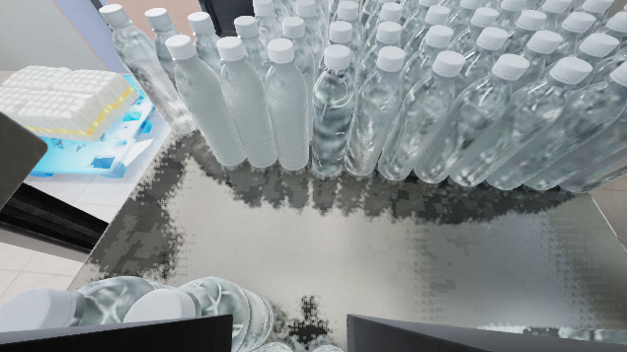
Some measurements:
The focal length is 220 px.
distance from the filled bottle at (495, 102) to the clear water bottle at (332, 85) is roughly 186mm
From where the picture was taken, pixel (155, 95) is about 373mm away.
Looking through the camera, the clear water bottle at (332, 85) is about 257mm away.
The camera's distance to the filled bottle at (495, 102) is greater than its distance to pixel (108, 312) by 120mm.
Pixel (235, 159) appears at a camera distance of 396mm.
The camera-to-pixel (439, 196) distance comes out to 382mm.
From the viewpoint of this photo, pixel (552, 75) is 241mm away.
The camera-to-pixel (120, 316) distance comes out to 137mm.
